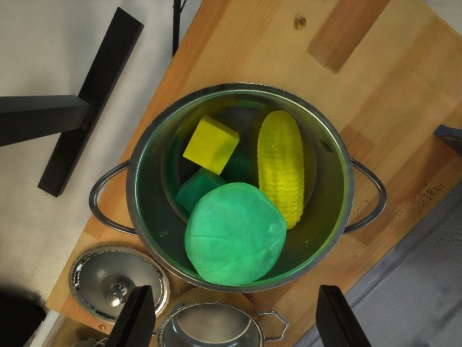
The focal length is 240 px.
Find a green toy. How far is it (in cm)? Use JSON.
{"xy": [230, 230], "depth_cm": 13.6}
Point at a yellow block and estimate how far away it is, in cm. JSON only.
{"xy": [216, 149], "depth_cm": 16.5}
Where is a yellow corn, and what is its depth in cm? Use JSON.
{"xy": [275, 142], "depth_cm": 16.1}
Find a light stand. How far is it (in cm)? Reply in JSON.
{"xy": [175, 41], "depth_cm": 60.6}
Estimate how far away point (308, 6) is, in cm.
16.6
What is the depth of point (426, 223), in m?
0.212
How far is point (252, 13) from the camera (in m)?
0.168
